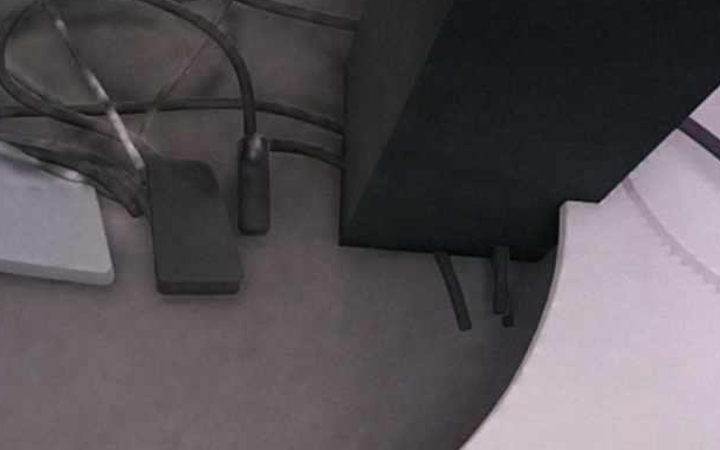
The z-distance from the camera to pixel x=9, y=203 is 27.7 in.
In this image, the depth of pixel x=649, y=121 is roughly 22.7 in.
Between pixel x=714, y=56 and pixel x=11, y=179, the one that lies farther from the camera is pixel x=11, y=179.
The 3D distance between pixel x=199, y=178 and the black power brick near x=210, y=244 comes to 1.8 in.
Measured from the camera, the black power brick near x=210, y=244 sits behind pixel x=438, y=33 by 8.7 in.
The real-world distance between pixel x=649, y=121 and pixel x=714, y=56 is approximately 2.6 in.
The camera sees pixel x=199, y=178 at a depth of 28.9 in.
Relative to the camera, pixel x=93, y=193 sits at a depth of 28.2 in.
